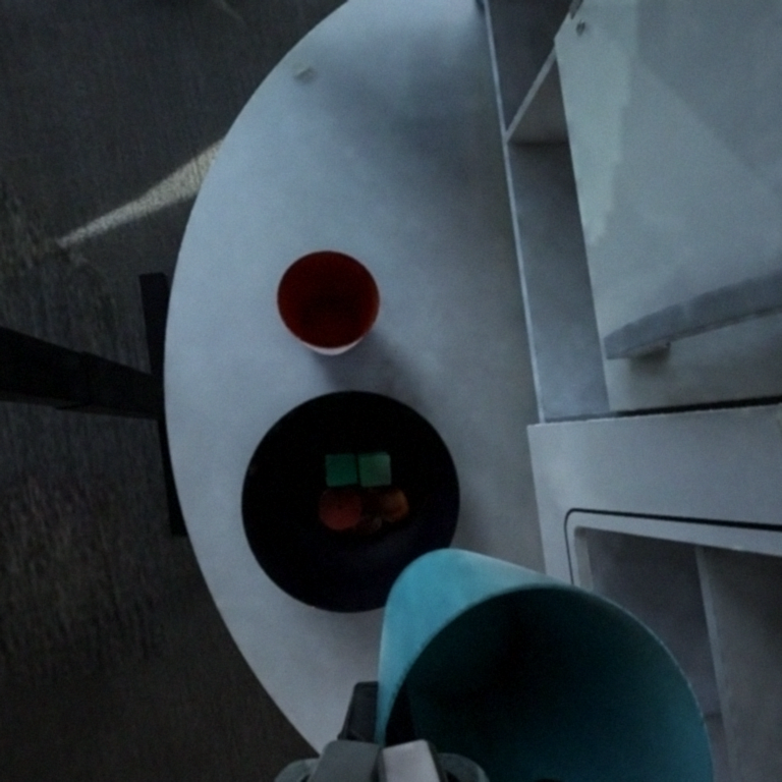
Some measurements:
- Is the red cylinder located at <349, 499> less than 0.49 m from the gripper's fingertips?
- yes
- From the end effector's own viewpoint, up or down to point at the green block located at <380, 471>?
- up
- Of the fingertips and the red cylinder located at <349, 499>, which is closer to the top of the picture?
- the red cylinder located at <349, 499>
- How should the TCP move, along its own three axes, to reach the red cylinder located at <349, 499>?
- 0.034 m left, then 0.016 m up, then 0.278 m forward
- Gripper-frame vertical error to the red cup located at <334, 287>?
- 0.205 m up
